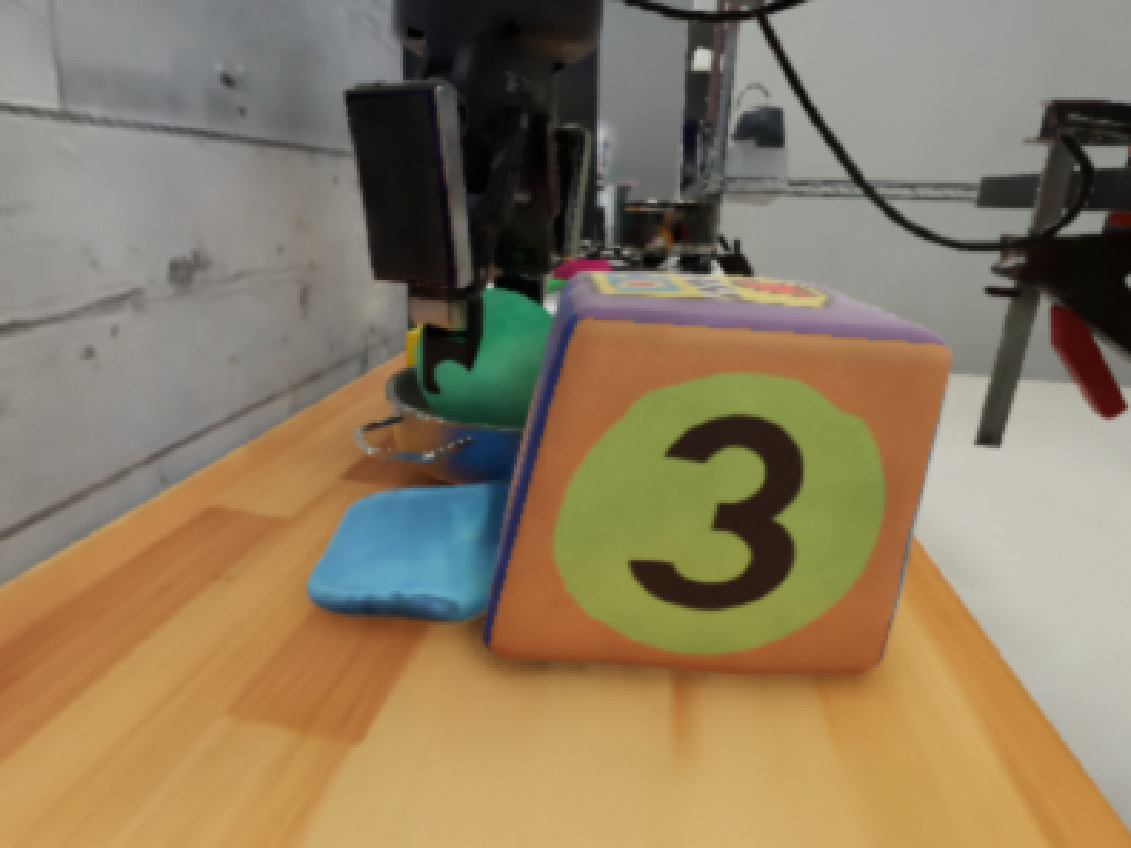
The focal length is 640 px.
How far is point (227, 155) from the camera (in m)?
0.241
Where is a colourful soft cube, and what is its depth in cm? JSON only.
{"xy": [698, 515], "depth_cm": 13.4}
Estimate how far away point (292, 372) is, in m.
0.295
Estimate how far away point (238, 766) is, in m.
0.119
